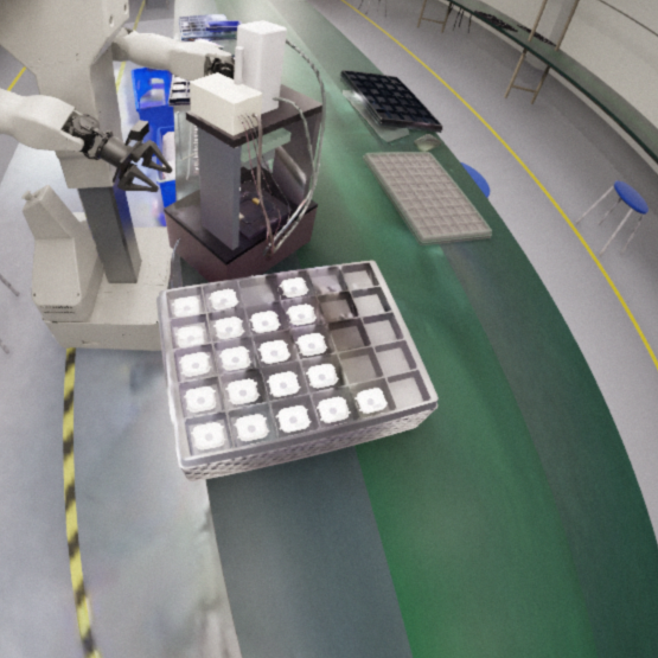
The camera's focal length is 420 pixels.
the black tray @ x=397, y=106 depth: 150.3 cm
the light grey tray @ x=422, y=196 depth: 118.7 cm
depth to pixel x=345, y=126: 137.5 cm
depth of pixel x=502, y=312: 101.0 cm
